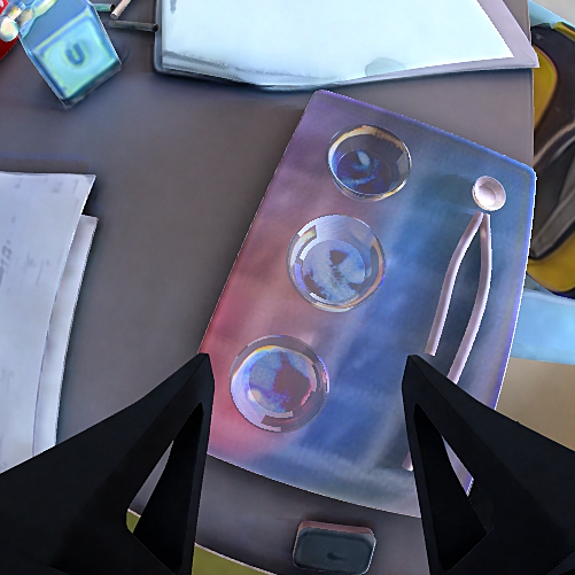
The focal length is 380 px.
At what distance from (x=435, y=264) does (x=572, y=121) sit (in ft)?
1.21

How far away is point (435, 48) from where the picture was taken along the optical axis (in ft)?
0.71

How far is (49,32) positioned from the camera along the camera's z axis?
0.17 m

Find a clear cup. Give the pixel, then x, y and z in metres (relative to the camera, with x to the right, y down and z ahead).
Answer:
(282, 368), at (-0.002, 0.036, 0.164)

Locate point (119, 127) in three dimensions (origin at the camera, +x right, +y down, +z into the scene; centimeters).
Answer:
(-11.5, -10.2, 22.1)

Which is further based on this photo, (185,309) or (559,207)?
(559,207)

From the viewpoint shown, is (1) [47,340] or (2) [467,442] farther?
(1) [47,340]

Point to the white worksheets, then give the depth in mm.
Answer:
[63, 312], 194 mm

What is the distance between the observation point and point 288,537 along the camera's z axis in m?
0.17

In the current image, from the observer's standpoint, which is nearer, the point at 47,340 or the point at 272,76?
the point at 47,340

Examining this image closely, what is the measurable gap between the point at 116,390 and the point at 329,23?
0.28 metres

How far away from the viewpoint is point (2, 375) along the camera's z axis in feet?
0.59

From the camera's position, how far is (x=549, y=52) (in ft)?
1.23

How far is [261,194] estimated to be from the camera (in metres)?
0.21

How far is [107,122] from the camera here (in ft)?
0.73

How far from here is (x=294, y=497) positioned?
0.17m

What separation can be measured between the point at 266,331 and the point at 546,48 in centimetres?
56.8

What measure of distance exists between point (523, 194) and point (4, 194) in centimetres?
32.6

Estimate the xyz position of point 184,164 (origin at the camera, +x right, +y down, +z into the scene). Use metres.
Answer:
(-0.063, -0.072, 0.213)
